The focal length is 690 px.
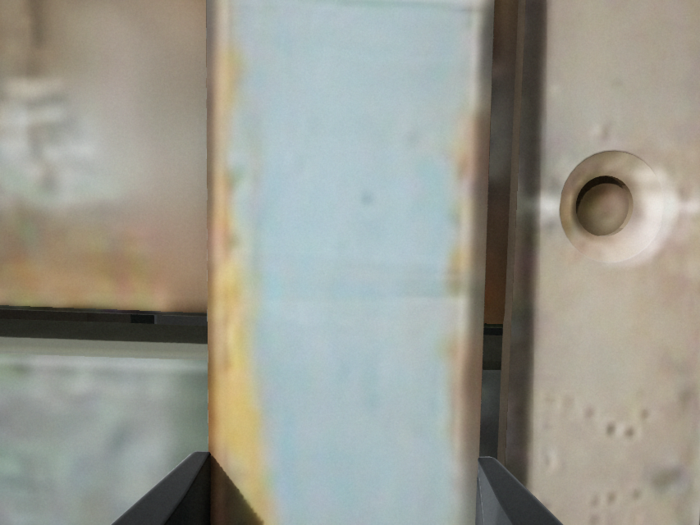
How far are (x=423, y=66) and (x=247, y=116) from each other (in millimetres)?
27

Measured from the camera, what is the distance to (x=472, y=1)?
0.102m

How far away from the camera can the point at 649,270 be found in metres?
0.134

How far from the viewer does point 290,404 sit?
0.353 feet

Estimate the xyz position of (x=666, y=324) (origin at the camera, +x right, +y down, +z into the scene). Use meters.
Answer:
(0.062, 0.012, 0.135)

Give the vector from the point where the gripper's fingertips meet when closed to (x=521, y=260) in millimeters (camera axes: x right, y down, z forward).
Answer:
(34, -36, 21)

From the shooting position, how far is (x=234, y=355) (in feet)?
0.351

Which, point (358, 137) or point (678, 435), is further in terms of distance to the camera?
point (678, 435)

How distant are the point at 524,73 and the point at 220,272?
0.069m

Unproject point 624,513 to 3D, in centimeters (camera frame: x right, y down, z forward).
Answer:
(5.5, 5.1, 13.9)

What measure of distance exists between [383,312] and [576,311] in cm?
4.9

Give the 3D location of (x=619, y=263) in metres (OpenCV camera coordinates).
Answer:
(0.052, 0.000, 0.134)

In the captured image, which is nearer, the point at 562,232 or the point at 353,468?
the point at 353,468

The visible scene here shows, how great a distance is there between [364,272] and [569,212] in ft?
0.170

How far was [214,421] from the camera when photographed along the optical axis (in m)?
0.108

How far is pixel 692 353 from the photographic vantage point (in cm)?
13.6

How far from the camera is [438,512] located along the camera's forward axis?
109 millimetres

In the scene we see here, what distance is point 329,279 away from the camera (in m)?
0.106

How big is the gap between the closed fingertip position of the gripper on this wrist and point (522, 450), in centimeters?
4.3

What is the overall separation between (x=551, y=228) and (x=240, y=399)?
6.7 centimetres

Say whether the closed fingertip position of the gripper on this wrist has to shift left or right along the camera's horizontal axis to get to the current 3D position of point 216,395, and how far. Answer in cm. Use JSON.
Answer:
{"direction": "left", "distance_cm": 2.0}

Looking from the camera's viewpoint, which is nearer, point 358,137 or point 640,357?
point 358,137

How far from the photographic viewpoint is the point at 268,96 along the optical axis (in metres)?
0.103

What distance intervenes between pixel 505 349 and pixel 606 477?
32 millimetres
